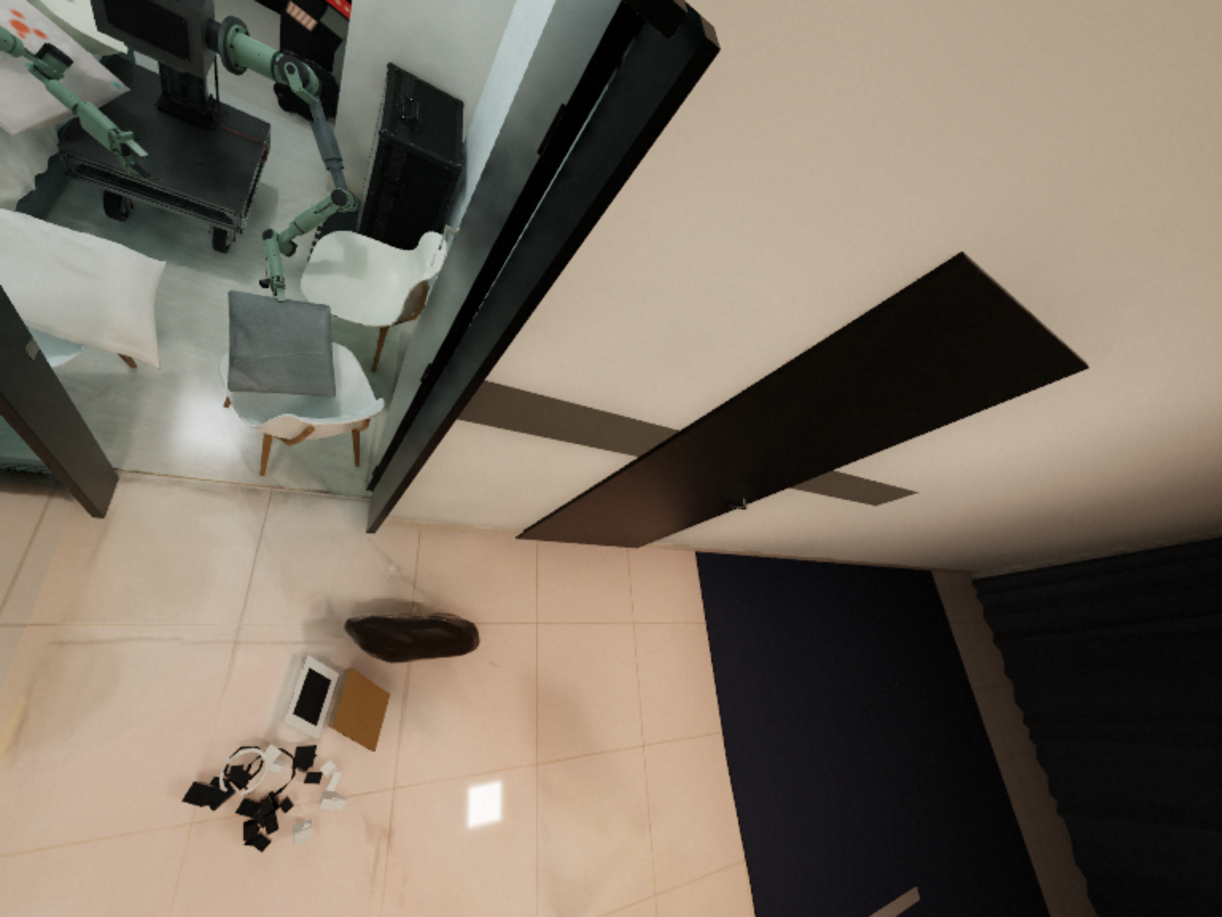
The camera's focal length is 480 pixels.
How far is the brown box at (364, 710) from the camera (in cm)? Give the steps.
True size ≈ 18.1 cm
Opposite edges: (335, 701), (384, 716)
Size in the image = √((384 − 335)² + (716 − 701)²) = 51 px
Distance from the camera = focal length × true size ÷ size in the image = 480 × 18.1 ÷ 51 = 170.4 cm
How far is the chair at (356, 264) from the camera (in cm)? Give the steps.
True size ≈ 53.8 cm
Opposite edges: (321, 237), (419, 313)
Size in the image = √((419 − 321)² + (313 − 237)²) = 124 px
Distance from the camera = focal length × true size ÷ size in the image = 480 × 53.8 ÷ 124 = 208.3 cm
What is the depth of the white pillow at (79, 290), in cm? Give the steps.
True size ≈ 33.5 cm
Opposite edges: (64, 338), (96, 237)
Size in the image = √((96 − 64)² + (338 − 237)²) = 106 px
Distance from the camera = focal length × true size ÷ size in the image = 480 × 33.5 ÷ 106 = 151.7 cm
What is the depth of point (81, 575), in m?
1.595
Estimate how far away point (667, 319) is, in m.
1.043
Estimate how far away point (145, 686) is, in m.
1.579
